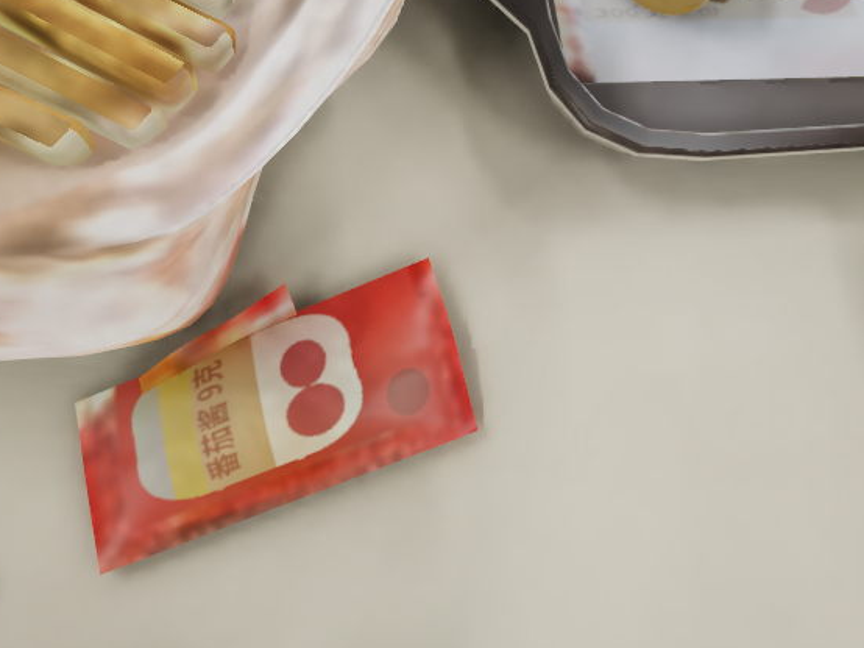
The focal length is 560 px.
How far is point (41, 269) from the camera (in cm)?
7.1
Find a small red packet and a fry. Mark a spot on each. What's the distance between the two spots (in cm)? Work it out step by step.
Small red packet: at (197, 450), depth ≈ 11.1 cm
Fry: at (50, 75), depth ≈ 10.4 cm
Difference across the image ≈ 7.6 cm
Depth difference = 11.1 - 10.4 = 0.7 cm
Distance = sqrt(difference across the image^2 + depth difference^2) = sqrt(7.6^2 + 0.7^2) = 7.6 cm
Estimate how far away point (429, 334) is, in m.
0.122
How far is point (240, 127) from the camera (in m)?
0.103
